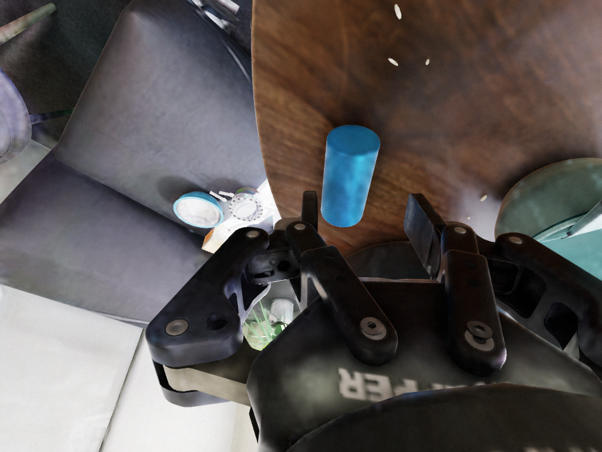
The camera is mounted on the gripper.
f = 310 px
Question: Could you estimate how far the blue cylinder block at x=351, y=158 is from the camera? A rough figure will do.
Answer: ~0.16m.

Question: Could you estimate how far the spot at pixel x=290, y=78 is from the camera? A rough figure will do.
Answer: ~0.16m.

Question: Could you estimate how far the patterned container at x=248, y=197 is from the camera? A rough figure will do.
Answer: ~1.15m.

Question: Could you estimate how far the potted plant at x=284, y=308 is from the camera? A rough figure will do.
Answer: ~1.42m.

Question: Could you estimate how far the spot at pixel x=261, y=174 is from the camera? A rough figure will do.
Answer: ~1.15m.

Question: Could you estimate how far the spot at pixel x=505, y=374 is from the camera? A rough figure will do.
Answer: ~0.07m.

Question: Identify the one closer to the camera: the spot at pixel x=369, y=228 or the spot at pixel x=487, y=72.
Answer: The spot at pixel x=487, y=72.

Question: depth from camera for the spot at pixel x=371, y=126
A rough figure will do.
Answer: ~0.18m.

